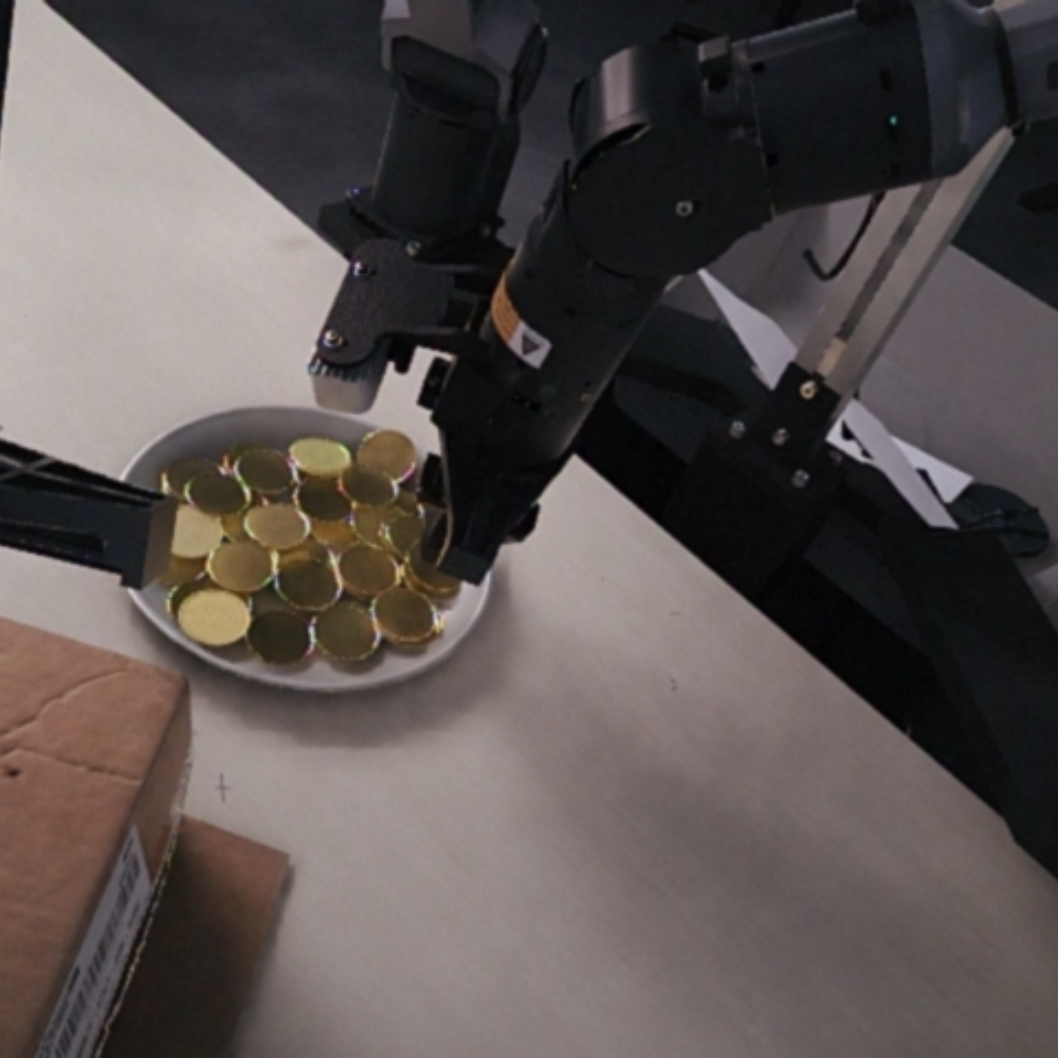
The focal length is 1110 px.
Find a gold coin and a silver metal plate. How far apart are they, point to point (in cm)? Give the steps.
Gold coin: at (236, 558), depth ~ 56.1 cm
Silver metal plate: at (413, 660), depth ~ 54.7 cm
Gap across the image ~ 10.2 cm
Depth gap = 56.1 - 54.7 = 1.4 cm
Distance = sqrt(gap across the image**2 + depth gap**2) = sqrt(10.2**2 + 1.4**2) = 10.3 cm
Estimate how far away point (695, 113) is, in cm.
35.1
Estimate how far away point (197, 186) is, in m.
0.819
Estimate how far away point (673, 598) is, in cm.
63.0
